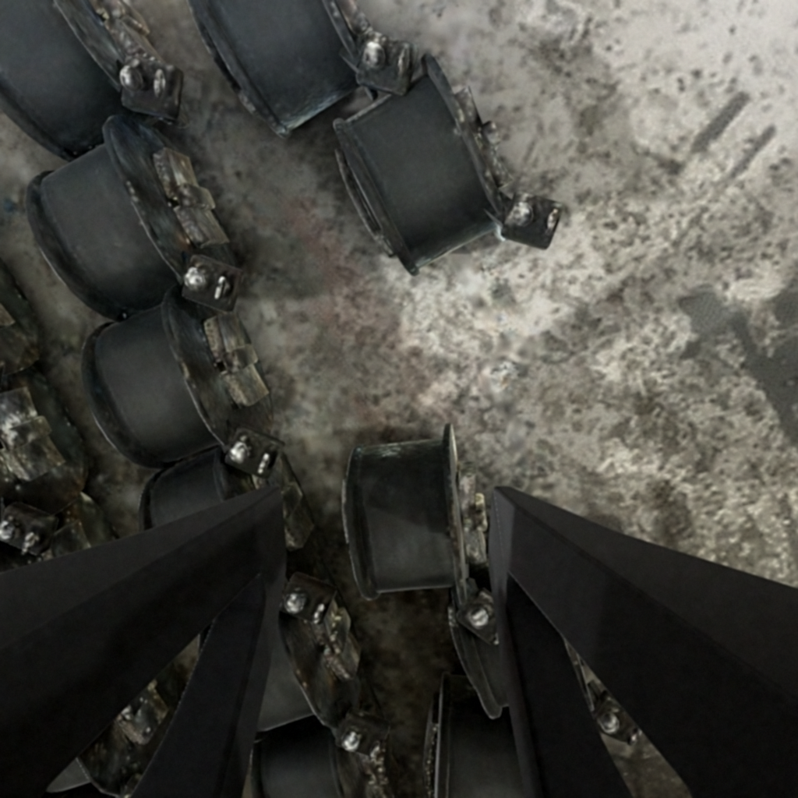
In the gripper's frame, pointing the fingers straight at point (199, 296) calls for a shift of 3.3cm left and 3.2cm up.
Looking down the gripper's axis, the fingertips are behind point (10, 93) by 3.0cm.
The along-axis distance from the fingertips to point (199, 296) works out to 2.2cm.
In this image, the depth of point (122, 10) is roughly 10.0cm.
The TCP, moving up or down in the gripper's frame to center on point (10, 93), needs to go 6.4cm up.
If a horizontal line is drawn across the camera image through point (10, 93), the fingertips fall below it.
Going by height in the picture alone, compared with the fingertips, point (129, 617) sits lower.
